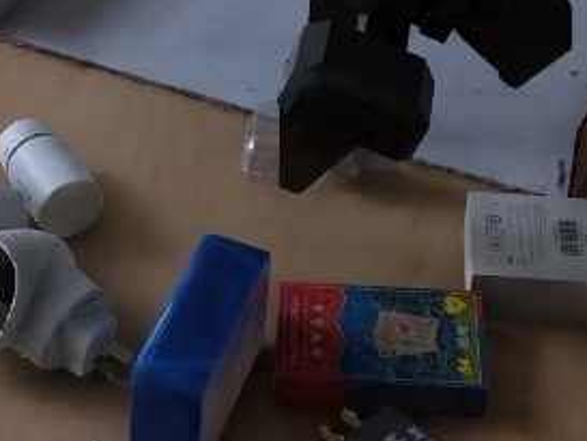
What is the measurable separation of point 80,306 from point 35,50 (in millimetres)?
245

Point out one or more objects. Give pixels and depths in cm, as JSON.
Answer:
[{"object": "white carton box", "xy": [555, 257], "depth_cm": 76.0}, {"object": "blue plastic box", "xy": [183, 371], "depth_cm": 65.3}, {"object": "white plug-in vaporizer", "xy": [44, 308], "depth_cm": 70.3}]

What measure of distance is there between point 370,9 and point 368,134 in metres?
0.068

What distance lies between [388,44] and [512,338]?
14.4 centimetres

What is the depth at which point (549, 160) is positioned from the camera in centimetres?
85.2

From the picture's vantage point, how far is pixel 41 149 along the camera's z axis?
79.4 cm

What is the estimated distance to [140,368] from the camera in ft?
2.141

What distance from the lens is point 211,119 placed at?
2.860 ft

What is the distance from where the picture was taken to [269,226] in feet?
2.654

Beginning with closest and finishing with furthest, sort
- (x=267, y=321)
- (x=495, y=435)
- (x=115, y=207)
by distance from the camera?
1. (x=495, y=435)
2. (x=267, y=321)
3. (x=115, y=207)

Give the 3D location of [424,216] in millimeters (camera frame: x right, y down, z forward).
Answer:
(63, -2, 819)

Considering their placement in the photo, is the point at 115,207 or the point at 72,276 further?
the point at 115,207

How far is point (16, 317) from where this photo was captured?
0.700 meters

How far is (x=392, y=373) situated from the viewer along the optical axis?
2.336ft

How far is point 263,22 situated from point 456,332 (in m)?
0.272

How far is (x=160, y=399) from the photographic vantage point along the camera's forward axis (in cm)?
65.5

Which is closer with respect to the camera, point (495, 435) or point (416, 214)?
point (495, 435)

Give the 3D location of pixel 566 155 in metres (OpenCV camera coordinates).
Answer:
(0.136, -0.032, 0.855)
